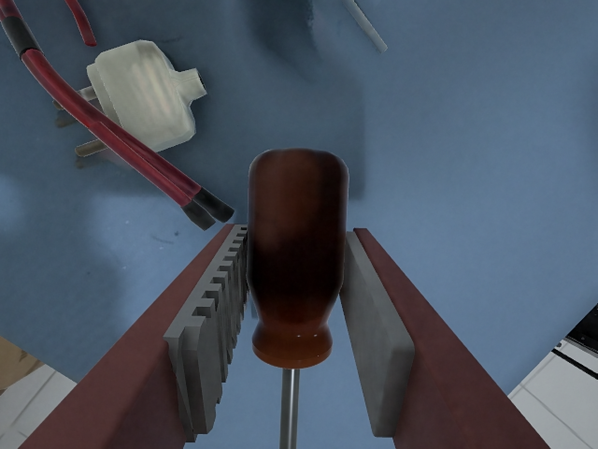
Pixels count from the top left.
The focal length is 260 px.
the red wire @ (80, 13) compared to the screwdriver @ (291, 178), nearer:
screwdriver
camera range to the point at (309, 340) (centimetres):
6.5
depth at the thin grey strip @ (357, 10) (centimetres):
10.8
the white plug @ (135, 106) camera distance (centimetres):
9.7
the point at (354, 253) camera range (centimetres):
5.9
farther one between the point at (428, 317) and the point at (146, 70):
point at (146, 70)
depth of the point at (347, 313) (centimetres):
6.2
